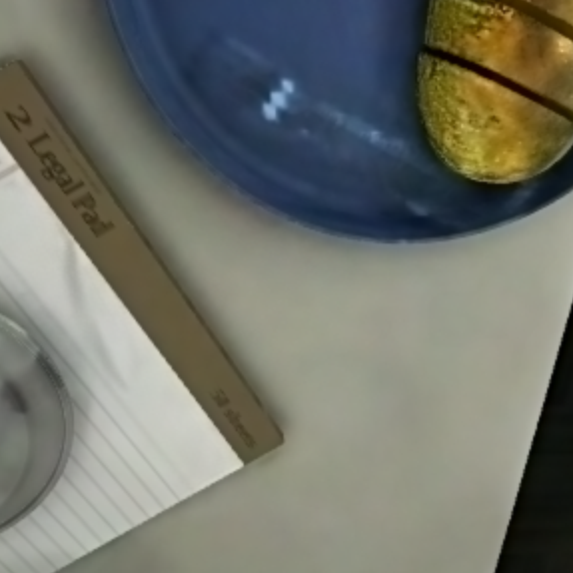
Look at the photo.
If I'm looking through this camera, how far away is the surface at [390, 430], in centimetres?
30.4 centimetres.

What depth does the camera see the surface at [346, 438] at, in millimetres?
302 millimetres.

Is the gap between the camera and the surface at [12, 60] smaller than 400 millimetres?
Yes.

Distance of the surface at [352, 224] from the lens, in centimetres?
22.7 centimetres.

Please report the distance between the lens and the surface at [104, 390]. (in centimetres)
26.1 centimetres.

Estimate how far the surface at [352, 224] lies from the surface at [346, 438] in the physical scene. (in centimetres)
12.8 centimetres.

